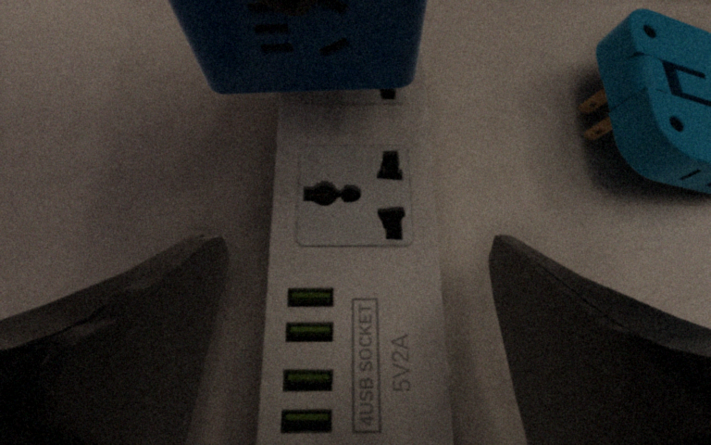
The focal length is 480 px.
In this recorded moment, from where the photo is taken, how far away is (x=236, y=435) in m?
0.15

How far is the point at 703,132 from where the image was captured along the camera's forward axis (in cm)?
16.1

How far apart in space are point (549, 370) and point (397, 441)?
41mm

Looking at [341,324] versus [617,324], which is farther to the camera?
[341,324]

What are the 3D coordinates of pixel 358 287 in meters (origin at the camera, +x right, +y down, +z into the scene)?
(0.001, 0.018, 0.133)

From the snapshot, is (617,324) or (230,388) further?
(230,388)

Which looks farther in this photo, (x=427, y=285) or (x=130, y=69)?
(x=130, y=69)

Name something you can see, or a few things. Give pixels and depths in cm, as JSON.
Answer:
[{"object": "light blue flat plug", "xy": [676, 107], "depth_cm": 16.1}]

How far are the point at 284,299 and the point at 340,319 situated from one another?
16 mm

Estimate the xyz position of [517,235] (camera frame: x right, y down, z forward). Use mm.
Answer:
(59, 5, 173)

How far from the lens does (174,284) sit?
109mm

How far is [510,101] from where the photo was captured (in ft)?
0.65

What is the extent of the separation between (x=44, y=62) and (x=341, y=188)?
0.15 meters

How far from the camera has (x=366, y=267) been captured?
0.443 feet

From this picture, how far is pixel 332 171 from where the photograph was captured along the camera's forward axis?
14.7 cm

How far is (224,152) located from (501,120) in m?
0.11

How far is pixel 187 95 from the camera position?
196 mm

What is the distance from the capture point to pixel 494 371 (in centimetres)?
15.5
